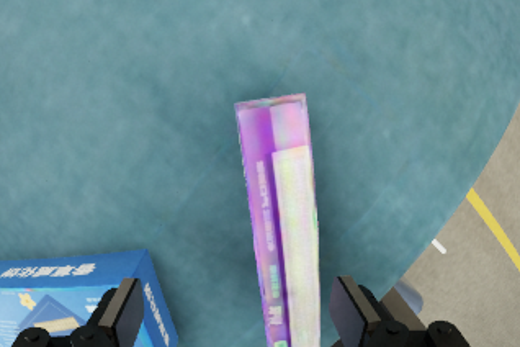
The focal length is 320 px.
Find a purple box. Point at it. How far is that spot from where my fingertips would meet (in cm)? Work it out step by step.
Where the fingertips would meet: at (237, 291), depth ≈ 13.7 cm
Purple box: at (286, 190), depth ≈ 17.7 cm
Forward = object depth − fingertip depth = 17.7 − 13.7 = 4.0 cm
Right of the fingertips ≈ 2.9 cm
Down from the fingertips ≈ -4.1 cm
Total distance = √(forward² + right² + down²) = √(4.0² + 2.9² + (-4.1)²) = 6.4 cm
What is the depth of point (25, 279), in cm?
20.9
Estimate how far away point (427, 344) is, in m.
0.078
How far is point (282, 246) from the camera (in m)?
0.182
